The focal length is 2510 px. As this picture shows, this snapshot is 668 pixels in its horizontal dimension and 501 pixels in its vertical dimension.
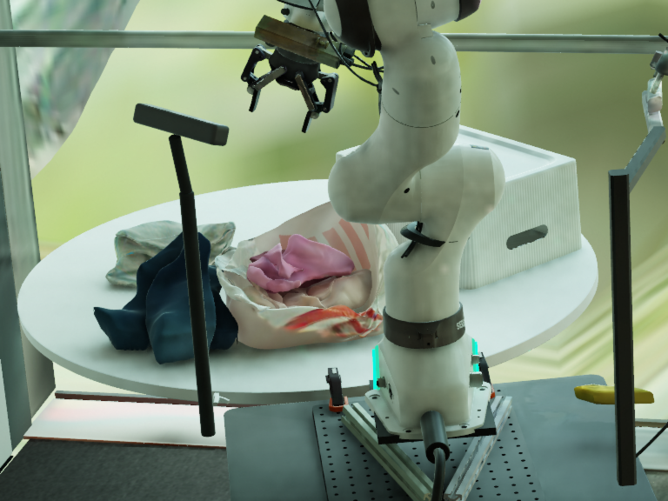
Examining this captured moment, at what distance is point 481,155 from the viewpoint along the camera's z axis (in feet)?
11.77

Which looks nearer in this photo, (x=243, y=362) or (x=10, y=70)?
(x=243, y=362)

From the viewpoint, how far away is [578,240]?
445.5 centimetres

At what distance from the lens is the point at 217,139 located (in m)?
3.56

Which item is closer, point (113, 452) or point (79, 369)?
point (79, 369)

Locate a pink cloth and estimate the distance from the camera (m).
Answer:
(277,275), 4.171 m

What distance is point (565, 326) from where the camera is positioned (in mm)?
4185

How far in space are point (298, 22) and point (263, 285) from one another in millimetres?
507

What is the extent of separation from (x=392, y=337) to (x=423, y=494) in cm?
24.8

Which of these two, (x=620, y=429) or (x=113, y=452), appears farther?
(x=113, y=452)

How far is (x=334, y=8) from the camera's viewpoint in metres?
3.36

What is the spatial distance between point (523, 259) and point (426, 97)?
1.04 meters

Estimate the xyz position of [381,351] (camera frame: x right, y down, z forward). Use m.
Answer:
(0.070, 0.149, 3.686)

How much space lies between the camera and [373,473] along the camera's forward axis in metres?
3.67

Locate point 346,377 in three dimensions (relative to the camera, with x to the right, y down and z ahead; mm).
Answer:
(20, 203, 4003)

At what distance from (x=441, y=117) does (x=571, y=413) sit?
2.094ft

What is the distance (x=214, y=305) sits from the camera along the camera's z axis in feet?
13.48

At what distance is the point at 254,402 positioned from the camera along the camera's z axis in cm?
398.3
